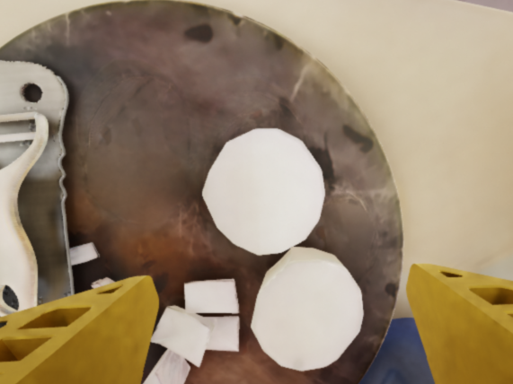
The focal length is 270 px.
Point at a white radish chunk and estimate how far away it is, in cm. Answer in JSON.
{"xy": [167, 333], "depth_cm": 16.3}
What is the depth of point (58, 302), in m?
0.071
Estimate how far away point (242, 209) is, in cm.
13.9
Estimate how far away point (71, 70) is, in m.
0.169
